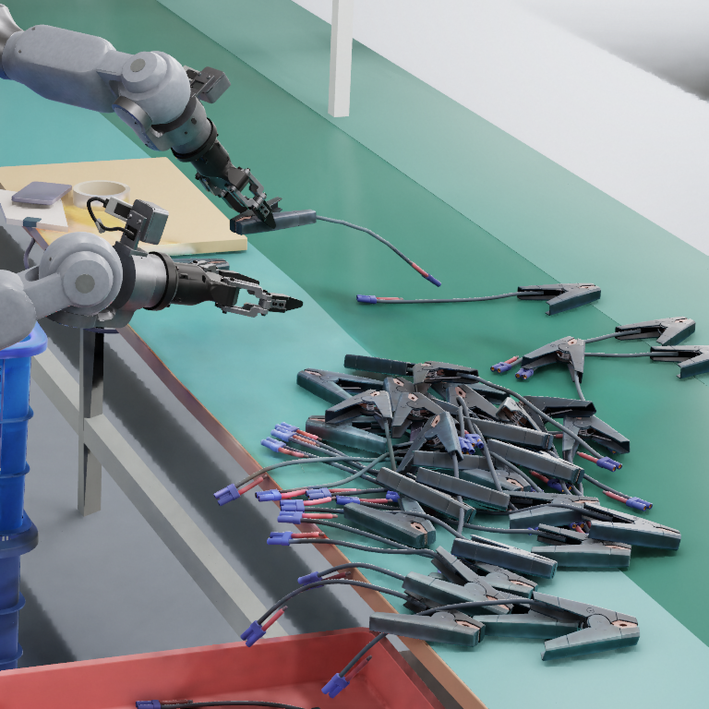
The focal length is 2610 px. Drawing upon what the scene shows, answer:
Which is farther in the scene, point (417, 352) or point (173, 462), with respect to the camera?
point (173, 462)

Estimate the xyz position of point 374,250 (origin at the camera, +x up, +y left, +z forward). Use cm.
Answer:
(16.4, -3.1, 412.5)

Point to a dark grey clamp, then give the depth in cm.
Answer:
[414, 410], 335.7 cm

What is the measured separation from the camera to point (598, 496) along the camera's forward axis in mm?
3248

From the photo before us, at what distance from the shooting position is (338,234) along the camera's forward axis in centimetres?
419.7

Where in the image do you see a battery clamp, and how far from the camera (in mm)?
[563,293], 3953 mm

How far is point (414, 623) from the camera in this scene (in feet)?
9.329

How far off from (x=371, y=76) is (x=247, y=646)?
229.4 cm

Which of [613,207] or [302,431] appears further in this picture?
[613,207]

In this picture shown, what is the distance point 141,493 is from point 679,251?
1.061 meters

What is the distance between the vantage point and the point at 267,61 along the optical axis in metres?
5.231

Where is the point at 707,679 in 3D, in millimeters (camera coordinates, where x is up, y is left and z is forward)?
(-349, -378, 2796)

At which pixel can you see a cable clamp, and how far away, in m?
(536, 358), 3.653 m

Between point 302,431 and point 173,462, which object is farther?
point 173,462

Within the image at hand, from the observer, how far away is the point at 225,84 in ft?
11.780

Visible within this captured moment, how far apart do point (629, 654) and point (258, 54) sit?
265.3 centimetres

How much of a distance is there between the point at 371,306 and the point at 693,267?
567mm

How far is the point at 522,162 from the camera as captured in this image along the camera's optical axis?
4.630 metres

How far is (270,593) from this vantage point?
4.666m

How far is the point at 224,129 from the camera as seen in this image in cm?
474.6
